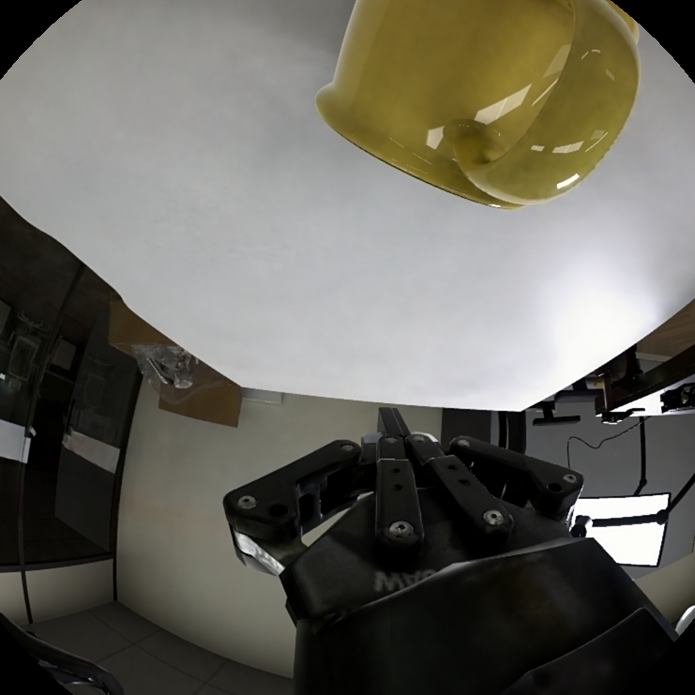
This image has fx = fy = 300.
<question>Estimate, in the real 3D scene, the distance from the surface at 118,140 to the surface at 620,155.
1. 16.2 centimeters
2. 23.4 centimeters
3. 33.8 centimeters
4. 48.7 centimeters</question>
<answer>3.</answer>
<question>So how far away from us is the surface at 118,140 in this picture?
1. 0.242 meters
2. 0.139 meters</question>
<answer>2.</answer>
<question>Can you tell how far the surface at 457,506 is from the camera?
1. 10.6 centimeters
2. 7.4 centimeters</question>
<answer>2.</answer>
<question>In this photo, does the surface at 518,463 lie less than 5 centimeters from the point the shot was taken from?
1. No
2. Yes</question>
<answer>1.</answer>
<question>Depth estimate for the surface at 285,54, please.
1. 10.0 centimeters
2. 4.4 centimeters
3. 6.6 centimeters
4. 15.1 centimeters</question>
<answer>1.</answer>
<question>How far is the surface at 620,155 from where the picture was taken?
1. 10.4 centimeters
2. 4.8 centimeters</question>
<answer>1.</answer>
